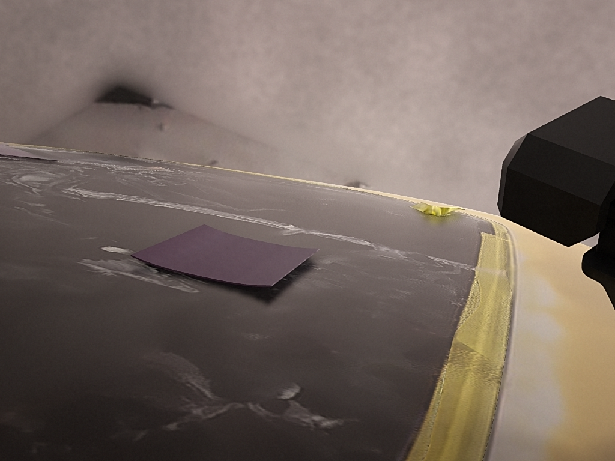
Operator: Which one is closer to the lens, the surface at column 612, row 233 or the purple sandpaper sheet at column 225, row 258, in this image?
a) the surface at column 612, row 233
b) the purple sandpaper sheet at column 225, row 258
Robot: a
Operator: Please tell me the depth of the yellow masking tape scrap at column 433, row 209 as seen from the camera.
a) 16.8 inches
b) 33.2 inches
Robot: b
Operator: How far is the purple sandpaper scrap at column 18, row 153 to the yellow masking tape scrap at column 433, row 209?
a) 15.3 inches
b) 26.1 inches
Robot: a
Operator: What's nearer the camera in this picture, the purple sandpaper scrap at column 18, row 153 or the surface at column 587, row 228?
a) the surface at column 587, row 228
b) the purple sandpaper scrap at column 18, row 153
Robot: a
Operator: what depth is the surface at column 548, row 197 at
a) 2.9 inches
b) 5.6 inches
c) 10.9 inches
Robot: c
